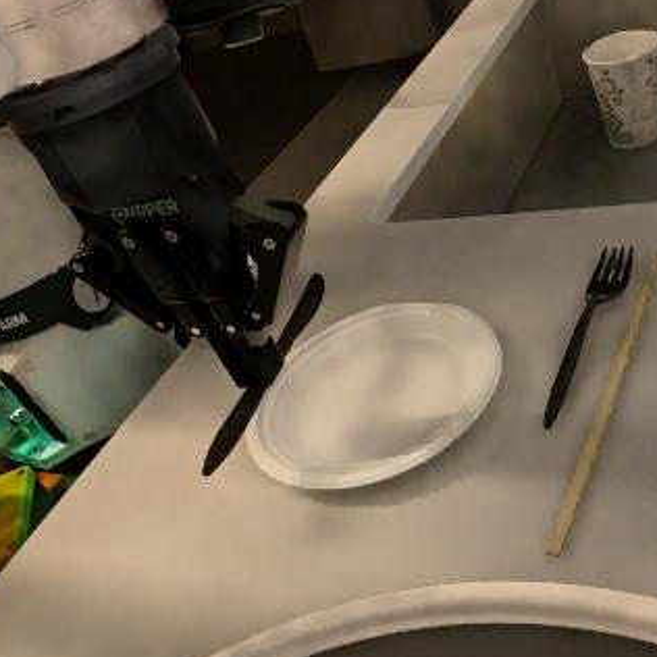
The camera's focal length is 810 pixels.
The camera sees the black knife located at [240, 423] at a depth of 41.9 cm.
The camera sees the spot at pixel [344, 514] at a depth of 41.2 cm.
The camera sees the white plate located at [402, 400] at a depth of 46.2 cm.
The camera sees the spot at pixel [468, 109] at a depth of 83.7 cm.
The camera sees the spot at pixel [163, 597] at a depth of 41.7 cm.
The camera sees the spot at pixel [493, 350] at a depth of 44.4 cm.
